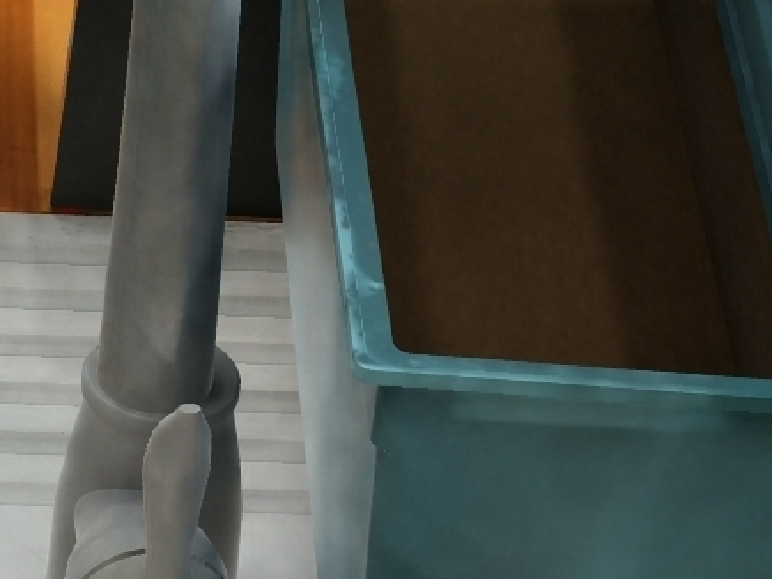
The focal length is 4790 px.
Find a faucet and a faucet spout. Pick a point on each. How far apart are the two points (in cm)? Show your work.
Faucet: pixel (154, 574), depth ≈ 93.0 cm
Faucet spout: pixel (169, 220), depth ≈ 93.5 cm
Difference across the image ≈ 6.9 cm
Depth difference = 93.5 - 93.0 = 0.5 cm
Distance = √(difference across the image² + depth difference²) = √(6.9² + 0.5²) = 6.9 cm
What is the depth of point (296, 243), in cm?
102.0
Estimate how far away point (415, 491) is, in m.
0.85
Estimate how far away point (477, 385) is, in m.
0.82
